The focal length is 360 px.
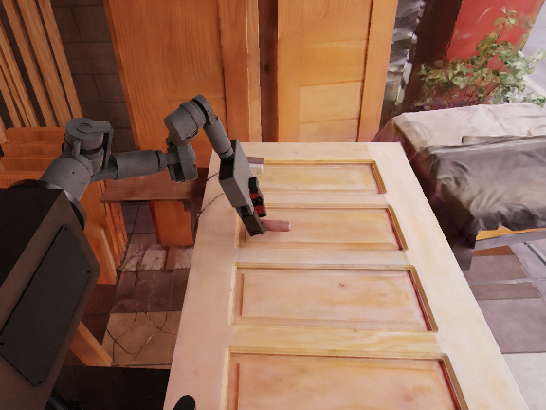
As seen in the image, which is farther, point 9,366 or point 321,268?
point 321,268

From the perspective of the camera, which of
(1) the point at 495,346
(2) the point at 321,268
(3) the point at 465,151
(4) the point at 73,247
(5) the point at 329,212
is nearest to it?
(4) the point at 73,247

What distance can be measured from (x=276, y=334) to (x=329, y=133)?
58.05 inches

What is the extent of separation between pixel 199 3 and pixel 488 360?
5.526 feet

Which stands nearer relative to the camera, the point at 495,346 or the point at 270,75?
the point at 495,346

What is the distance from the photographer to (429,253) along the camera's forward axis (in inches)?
45.97

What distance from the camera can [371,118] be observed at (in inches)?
84.85

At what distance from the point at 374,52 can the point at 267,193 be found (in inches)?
44.01

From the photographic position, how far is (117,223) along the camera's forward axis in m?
2.176

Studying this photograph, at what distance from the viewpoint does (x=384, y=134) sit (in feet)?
6.177

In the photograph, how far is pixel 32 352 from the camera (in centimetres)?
54.0

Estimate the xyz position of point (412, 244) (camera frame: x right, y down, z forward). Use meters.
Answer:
(0.435, 0.124, 1.195)

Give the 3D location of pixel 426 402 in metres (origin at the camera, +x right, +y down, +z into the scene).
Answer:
(0.340, 0.444, 0.855)

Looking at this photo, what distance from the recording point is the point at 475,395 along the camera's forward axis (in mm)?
863

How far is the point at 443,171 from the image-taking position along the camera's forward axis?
1.517 m

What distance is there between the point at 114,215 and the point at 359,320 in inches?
65.53

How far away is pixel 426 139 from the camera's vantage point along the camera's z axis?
1721mm

